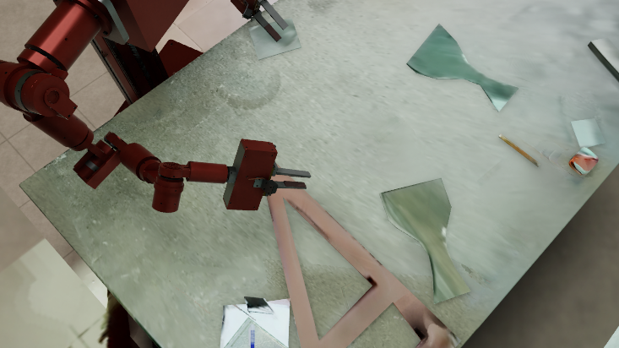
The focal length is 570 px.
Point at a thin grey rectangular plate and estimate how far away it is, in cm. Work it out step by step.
Location: (263, 40)
Edge pixels: (253, 44), (296, 31)
Span in pixels = √((296 - 253)² + (44 - 31)²) = 45 px
True span ≈ 13.5 cm
Distance = focal length · true span / span in pixels = 570 · 13.5 / 45 = 171.0 cm
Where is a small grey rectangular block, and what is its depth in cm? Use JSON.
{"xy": [614, 62], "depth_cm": 175.7}
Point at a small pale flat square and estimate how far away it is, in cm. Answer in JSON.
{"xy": [583, 137], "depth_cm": 167.4}
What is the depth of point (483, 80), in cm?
171.2
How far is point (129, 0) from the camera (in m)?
1.096
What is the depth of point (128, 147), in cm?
127.1
